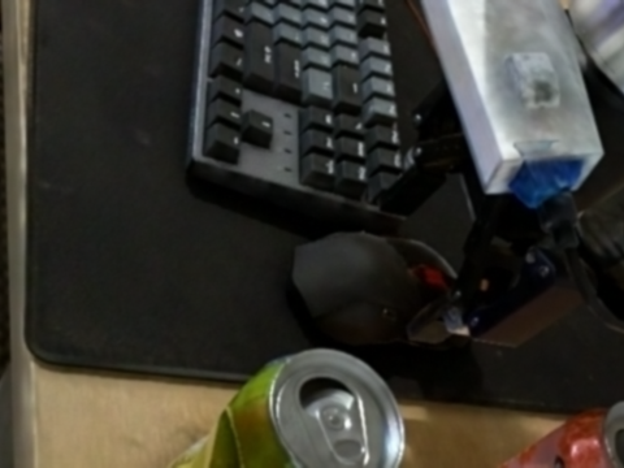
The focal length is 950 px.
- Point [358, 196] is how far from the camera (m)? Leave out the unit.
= 0.541
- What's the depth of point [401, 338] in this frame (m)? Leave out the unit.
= 0.512
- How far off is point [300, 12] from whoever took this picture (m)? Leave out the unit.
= 0.610
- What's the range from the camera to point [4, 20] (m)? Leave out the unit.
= 0.555
